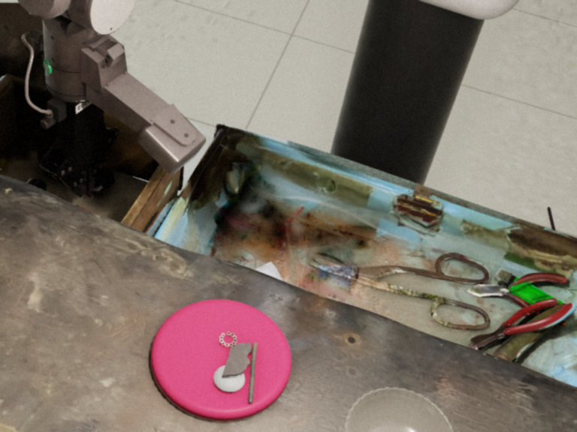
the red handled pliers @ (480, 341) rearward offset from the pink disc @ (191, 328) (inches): 6
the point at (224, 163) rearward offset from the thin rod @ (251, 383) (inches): 11
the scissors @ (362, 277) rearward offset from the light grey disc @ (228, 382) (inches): 9
